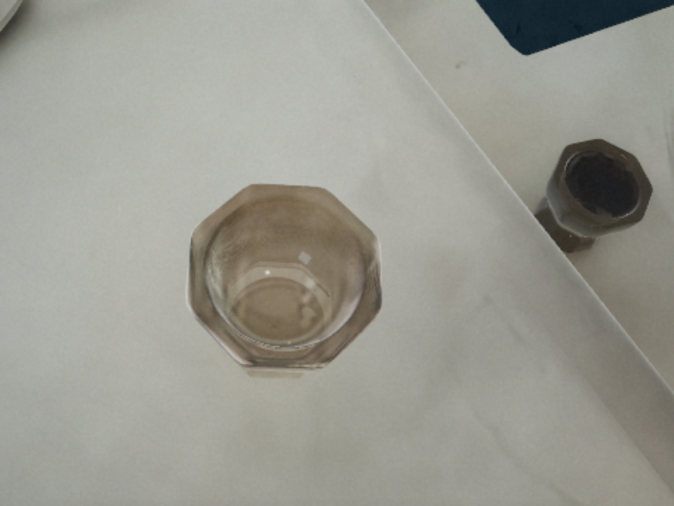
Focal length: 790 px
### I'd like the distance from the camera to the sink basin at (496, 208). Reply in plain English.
Judging by eye, the sink basin at (496, 208) is 185 mm from the camera.

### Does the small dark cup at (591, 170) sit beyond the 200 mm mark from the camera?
Yes

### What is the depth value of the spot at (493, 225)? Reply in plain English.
In this image, the depth of the spot at (493, 225) is roughly 183 mm.

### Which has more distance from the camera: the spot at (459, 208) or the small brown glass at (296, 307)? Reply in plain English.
Between the small brown glass at (296, 307) and the spot at (459, 208), the more distant from the lens is the spot at (459, 208).

